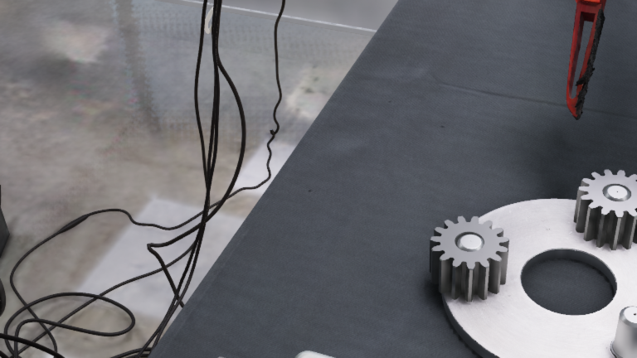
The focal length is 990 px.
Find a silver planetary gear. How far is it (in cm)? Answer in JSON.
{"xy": [451, 273], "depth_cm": 52.9}
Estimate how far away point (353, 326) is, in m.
0.532
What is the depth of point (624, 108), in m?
0.669
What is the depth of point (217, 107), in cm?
155.5
